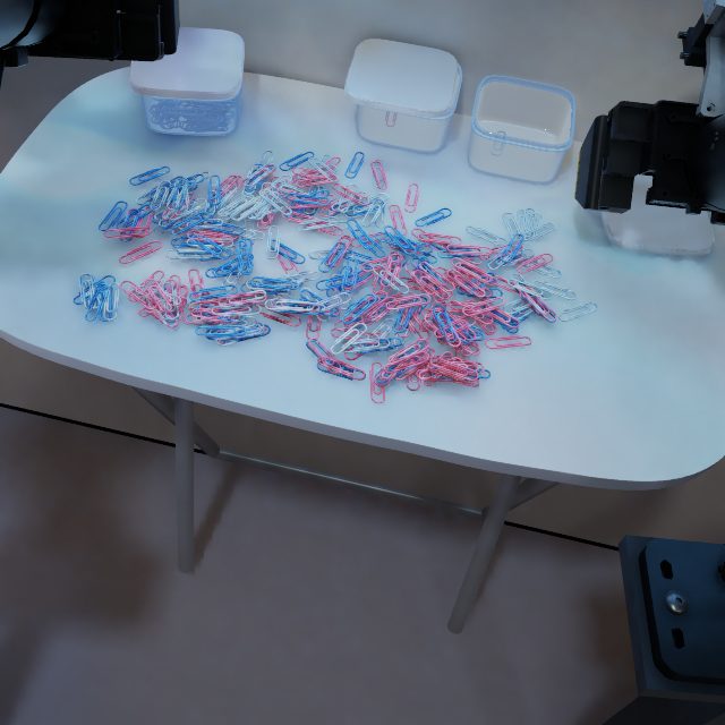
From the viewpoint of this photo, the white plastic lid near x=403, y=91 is 23.9 in away.
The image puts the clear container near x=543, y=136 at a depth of 26.0 in.
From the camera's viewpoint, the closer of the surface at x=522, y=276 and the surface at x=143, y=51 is the surface at x=143, y=51.
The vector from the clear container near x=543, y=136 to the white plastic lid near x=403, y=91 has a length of 5.0 in.
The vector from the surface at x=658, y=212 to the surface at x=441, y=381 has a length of 9.3 in.
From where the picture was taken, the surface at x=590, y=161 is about 21.1 in away.
